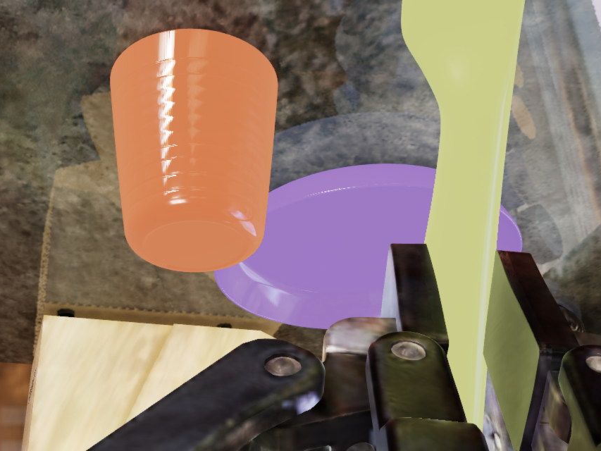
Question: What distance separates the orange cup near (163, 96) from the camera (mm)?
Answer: 350

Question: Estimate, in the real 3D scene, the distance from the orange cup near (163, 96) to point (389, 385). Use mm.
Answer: 256

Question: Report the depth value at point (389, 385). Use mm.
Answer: 114

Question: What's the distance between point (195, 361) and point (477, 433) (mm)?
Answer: 517

